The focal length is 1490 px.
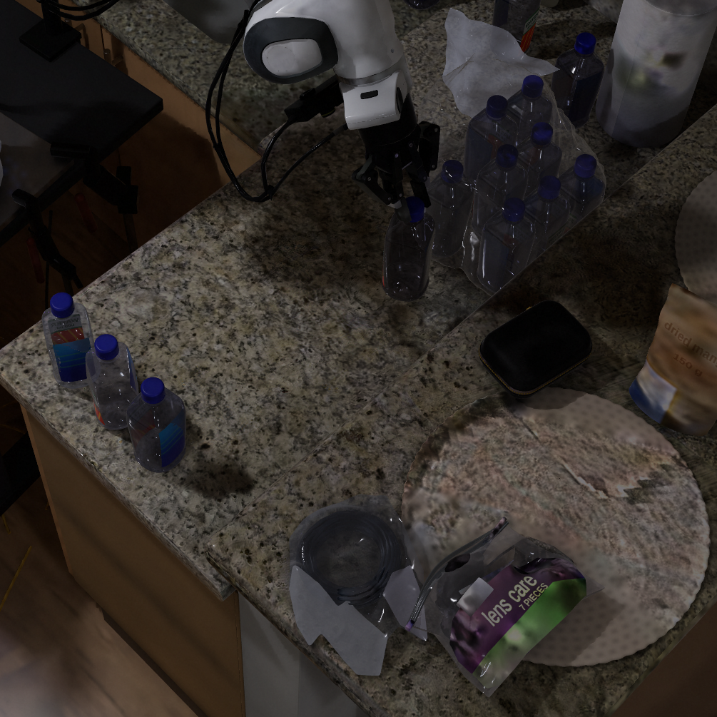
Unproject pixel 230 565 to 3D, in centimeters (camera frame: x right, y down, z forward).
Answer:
(-15.8, 25.4, 183.4)

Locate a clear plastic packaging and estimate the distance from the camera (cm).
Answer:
(377, 582), 179.4 cm

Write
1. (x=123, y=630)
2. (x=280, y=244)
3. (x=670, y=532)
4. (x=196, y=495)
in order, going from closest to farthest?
1. (x=670, y=532)
2. (x=196, y=495)
3. (x=280, y=244)
4. (x=123, y=630)

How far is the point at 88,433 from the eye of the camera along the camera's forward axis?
2053mm

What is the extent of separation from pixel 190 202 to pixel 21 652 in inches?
35.11

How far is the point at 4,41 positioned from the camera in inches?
97.24

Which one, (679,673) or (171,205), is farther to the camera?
(171,205)

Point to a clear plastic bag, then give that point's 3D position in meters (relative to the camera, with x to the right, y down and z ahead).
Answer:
(463, 603), at (0.123, 0.286, 1.746)

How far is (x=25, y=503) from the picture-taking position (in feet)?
9.615

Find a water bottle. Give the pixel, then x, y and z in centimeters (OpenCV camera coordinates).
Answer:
(149, 435), at (-27.0, 9.9, 192.4)

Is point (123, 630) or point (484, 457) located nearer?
point (484, 457)

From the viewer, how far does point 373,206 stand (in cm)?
228.4

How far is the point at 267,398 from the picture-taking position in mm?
2095

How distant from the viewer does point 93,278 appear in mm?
3221

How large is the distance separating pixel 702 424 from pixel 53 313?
2.814ft

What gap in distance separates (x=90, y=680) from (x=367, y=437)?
107.3cm

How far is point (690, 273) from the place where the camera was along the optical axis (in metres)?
2.092

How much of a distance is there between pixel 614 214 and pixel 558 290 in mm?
163

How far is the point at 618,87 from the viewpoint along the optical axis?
7.524 feet

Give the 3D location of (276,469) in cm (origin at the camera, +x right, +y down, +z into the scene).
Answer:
(-11.2, 15.2, 203.6)

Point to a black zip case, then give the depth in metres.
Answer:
(528,361), 1.935 metres
